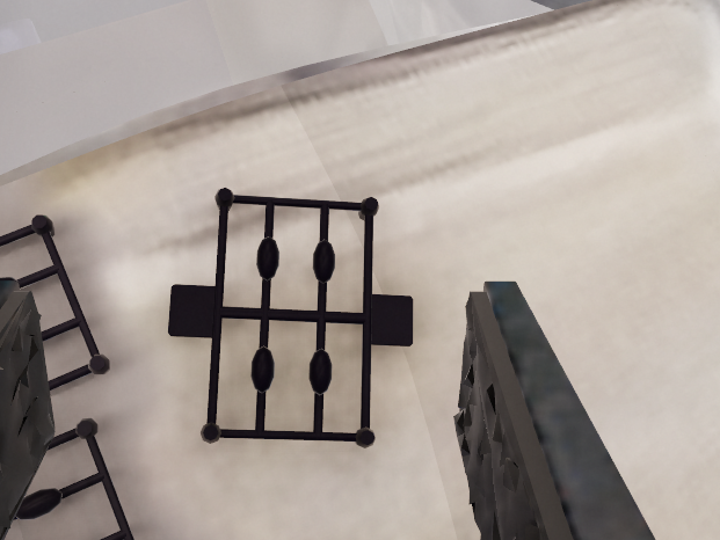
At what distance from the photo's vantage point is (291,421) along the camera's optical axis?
0.219m

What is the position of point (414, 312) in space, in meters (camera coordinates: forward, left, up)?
(0.230, -0.015, -0.011)

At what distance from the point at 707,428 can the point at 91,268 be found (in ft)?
0.559

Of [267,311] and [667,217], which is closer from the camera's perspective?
[267,311]

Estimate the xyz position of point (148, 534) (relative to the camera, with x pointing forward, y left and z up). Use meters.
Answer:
(0.207, 0.052, -0.065)

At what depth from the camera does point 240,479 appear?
214mm

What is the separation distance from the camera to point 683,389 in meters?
0.236

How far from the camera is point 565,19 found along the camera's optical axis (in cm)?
25.4

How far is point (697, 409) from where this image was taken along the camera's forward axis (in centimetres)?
23.5

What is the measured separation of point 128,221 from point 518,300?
14.5 centimetres

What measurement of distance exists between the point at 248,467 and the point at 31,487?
0.053 m

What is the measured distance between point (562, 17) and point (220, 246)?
4.91 inches

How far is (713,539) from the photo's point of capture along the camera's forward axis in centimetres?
22.9

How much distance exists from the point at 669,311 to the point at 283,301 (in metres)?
0.108

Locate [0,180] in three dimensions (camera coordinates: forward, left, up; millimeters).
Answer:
(269, 116, 29)

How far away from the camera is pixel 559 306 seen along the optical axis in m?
0.237

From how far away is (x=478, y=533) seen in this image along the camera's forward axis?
0.221 m

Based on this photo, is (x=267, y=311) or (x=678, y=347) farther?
(x=678, y=347)

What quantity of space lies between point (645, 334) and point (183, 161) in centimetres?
13.5

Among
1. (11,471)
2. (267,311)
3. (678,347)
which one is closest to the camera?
(11,471)

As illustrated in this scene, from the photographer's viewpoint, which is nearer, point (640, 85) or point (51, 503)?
point (51, 503)

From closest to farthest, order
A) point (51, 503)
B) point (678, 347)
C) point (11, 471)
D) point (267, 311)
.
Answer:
1. point (11, 471)
2. point (51, 503)
3. point (267, 311)
4. point (678, 347)

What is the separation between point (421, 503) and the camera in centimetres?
22.0
